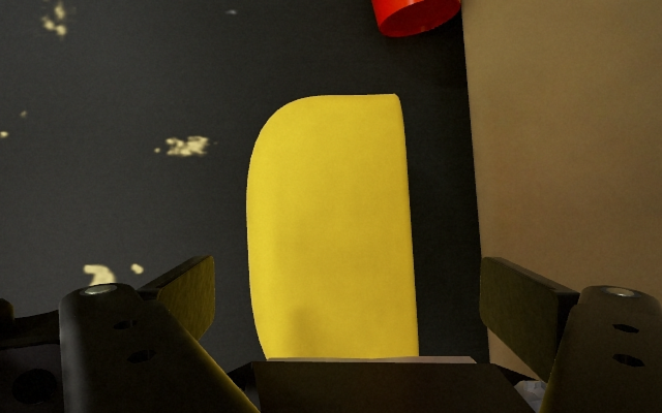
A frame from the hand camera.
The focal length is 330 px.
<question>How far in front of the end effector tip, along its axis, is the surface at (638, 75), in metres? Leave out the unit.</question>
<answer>0.041</answer>
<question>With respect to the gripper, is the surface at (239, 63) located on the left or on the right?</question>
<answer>left</answer>
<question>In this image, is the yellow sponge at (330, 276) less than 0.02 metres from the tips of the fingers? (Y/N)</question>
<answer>N</answer>
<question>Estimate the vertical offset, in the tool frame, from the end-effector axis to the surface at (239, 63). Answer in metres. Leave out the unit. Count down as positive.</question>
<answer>-0.116</answer>
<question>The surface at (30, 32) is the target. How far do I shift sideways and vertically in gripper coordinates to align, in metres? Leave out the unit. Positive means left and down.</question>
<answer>0.198, -0.129</answer>
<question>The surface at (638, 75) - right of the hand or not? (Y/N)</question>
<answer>Y</answer>
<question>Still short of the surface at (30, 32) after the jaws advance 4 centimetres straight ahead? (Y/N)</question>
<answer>Y</answer>
